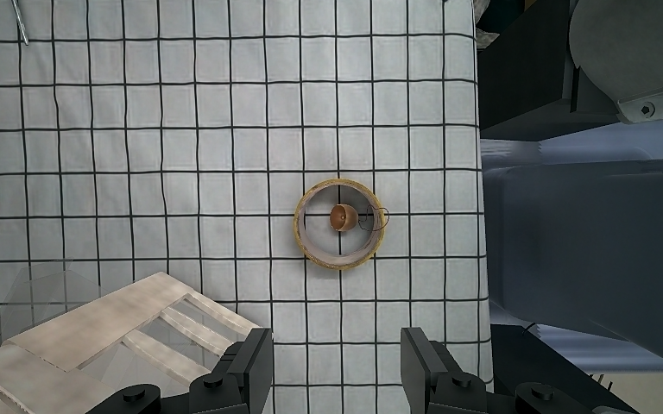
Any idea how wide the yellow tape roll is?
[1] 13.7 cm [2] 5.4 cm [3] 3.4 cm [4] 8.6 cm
4
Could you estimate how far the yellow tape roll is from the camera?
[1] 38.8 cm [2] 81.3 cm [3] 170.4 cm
1
